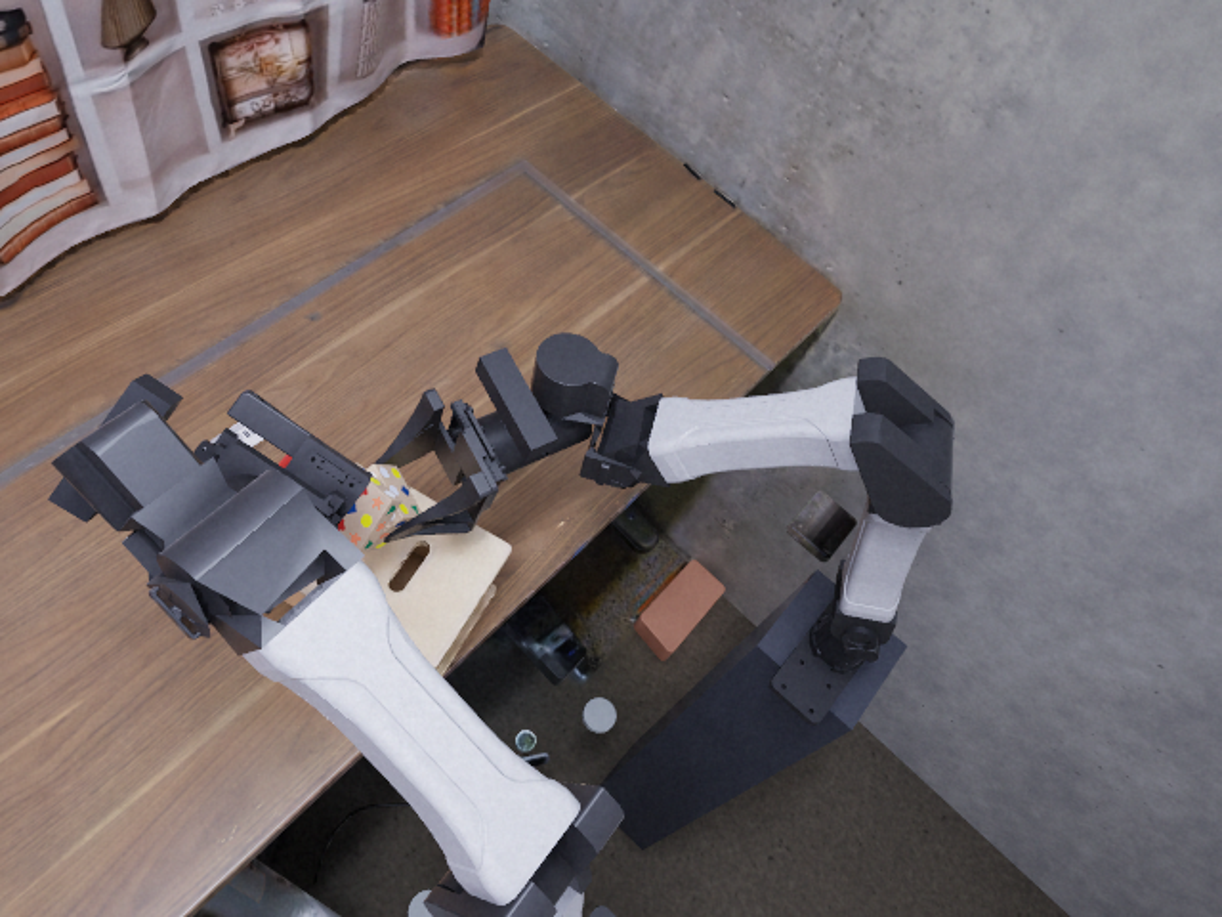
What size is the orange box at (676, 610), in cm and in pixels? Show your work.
True size: about 21.7 cm
Endpoints: (647, 644), (710, 571)
Size in pixels = sqrt((710 - 647)^2 + (644 - 571)^2) = 96 px
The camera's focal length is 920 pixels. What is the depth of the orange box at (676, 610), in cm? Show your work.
Depth = focal length * true size / size in pixels = 920 * 21.7 / 96 = 208.0 cm
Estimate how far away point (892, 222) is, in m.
1.292
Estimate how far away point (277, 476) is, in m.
0.460
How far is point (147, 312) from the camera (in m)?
1.092
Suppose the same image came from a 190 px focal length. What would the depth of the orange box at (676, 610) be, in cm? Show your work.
Depth = focal length * true size / size in pixels = 190 * 21.7 / 96 = 42.9 cm
